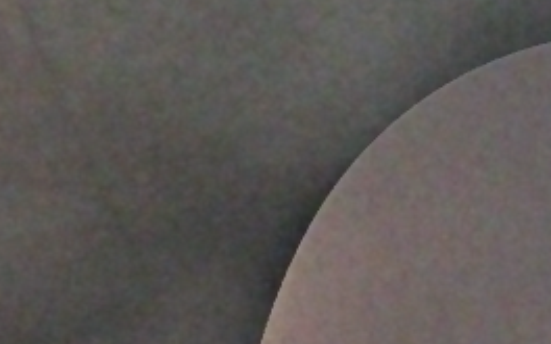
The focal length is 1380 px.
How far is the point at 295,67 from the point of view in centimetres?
23.2

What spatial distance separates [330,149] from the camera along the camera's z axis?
240mm

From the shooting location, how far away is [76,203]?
0.245 meters

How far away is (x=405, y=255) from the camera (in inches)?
6.46

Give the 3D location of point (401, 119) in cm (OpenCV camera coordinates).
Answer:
(1.9, -0.8, 20.8)

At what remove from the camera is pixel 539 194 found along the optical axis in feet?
0.519

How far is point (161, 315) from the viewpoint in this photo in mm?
258

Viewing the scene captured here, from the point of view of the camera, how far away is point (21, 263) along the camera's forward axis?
0.823ft

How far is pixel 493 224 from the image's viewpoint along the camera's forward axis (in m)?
0.158

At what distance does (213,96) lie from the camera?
9.23 inches

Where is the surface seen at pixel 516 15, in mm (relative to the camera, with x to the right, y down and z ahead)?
(39, -25, 229)
